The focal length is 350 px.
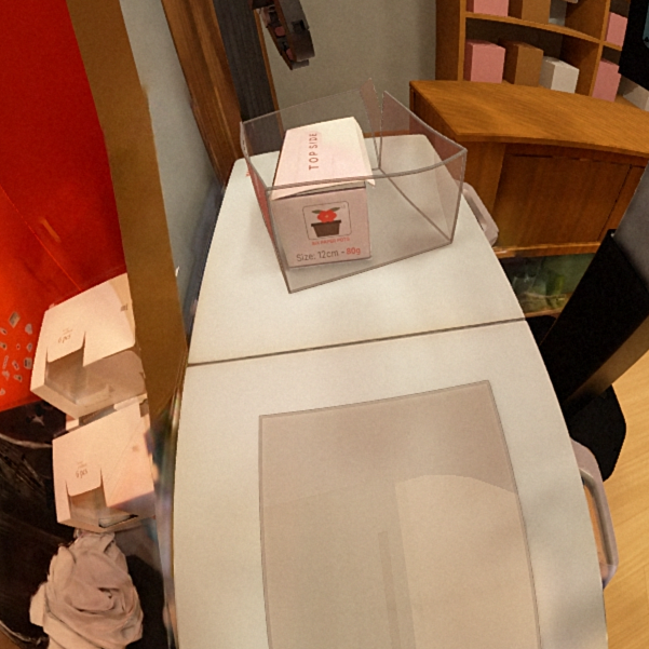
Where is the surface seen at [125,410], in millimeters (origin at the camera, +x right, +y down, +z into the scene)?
(-447, 191, 673)

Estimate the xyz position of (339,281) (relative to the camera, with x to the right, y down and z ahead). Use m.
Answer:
(0.021, -0.060, 0.474)

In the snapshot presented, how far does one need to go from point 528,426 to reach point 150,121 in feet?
2.281

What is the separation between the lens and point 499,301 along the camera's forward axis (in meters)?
0.417

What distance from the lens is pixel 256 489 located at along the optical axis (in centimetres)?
33.0

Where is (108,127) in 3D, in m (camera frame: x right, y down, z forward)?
(-0.389, -0.347, 0.463)

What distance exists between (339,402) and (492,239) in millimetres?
363

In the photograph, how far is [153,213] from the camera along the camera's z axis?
524 mm

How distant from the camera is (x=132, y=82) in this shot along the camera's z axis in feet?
1.342

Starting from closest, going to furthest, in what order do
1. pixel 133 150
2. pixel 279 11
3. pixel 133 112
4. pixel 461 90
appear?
pixel 279 11, pixel 133 112, pixel 133 150, pixel 461 90

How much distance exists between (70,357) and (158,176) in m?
0.569

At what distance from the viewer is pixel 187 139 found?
605mm

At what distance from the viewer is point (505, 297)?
419mm

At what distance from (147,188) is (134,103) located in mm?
155

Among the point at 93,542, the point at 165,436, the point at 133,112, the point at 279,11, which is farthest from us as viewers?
the point at 93,542

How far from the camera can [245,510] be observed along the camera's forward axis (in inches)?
12.52

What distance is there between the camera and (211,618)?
251mm

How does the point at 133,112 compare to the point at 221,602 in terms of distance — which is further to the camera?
the point at 133,112

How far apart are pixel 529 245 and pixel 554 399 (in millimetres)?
677

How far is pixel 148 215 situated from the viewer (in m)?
0.527

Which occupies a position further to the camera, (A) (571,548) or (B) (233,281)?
(B) (233,281)

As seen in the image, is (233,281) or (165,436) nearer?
(233,281)

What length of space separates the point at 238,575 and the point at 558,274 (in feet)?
3.988
